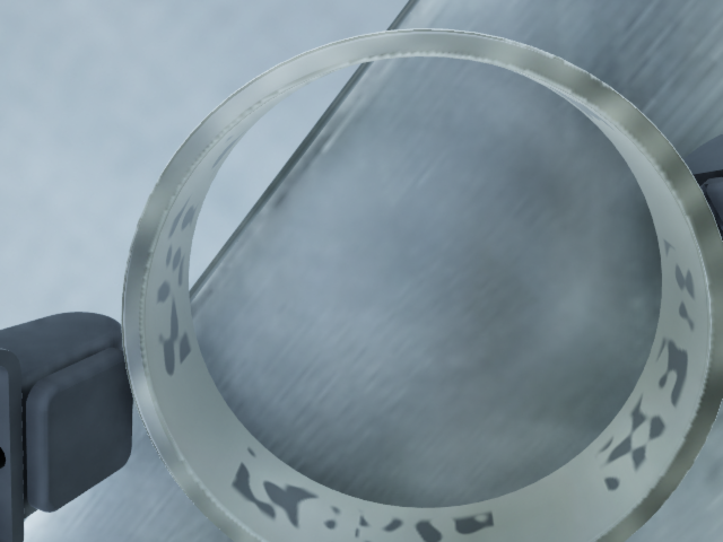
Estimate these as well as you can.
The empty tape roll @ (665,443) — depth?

12.0 centimetres

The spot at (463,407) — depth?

17.7 centimetres

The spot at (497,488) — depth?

18.1 centimetres

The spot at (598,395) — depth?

17.5 centimetres

